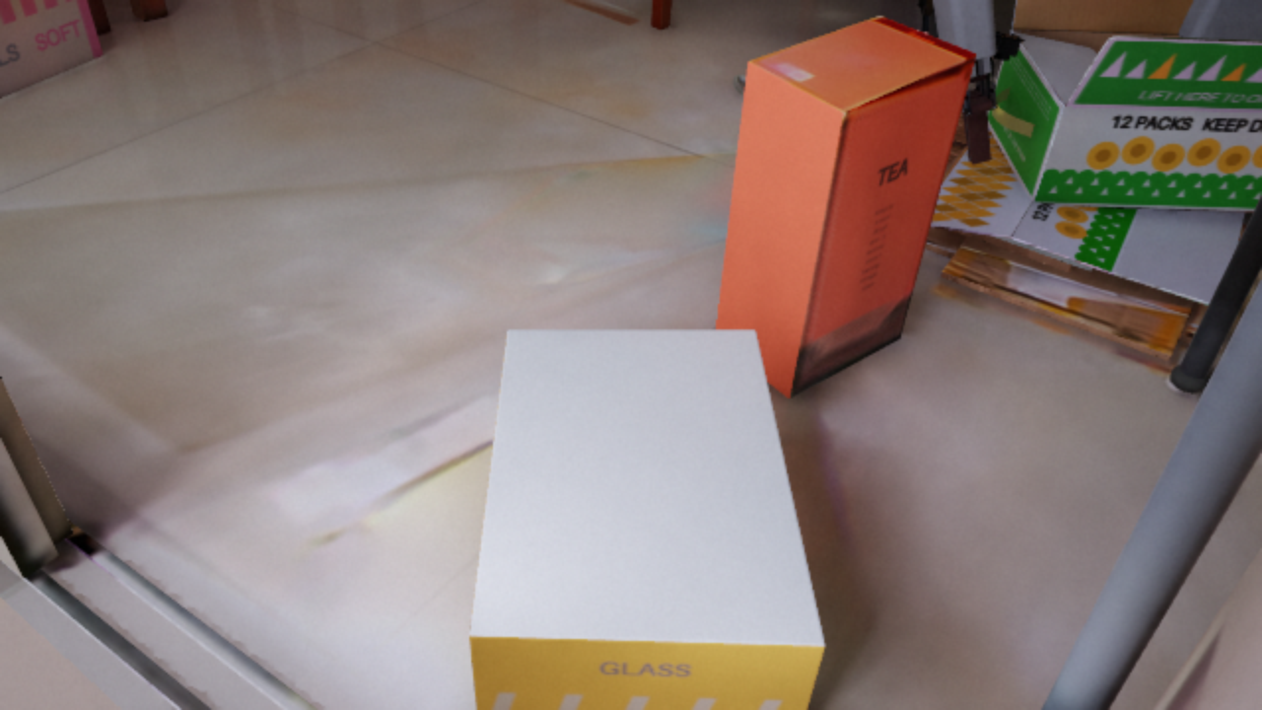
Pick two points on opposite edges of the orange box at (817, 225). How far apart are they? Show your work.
True size: about 33.7 cm
Edge pixels: (774, 386), (873, 18)
Size in the image = sqrt((873 - 774)^2 + (386 - 18)^2) = 381 px
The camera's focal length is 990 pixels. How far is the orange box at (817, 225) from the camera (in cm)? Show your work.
Distance from the camera = focal length * true size / size in the image = 990 * 33.7 / 381 = 87.6 cm
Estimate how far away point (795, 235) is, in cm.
83.4
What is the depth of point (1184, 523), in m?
0.371
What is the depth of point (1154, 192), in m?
1.104
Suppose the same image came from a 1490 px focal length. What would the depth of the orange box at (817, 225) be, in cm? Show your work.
Distance from the camera = focal length * true size / size in the image = 1490 * 33.7 / 381 = 131.8 cm
